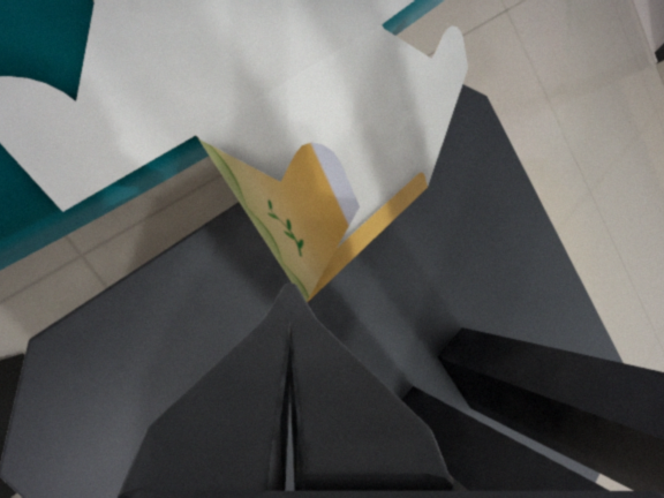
**Can you tell how far the partly folded box seen at (292, 151) is from the camera? Measure in mm.**
157

**Estimate how far from the lens pixel (171, 357) is. Measure in mm.**
203

**depth from camera for pixel (459, 74)
Measure in mm.**
225

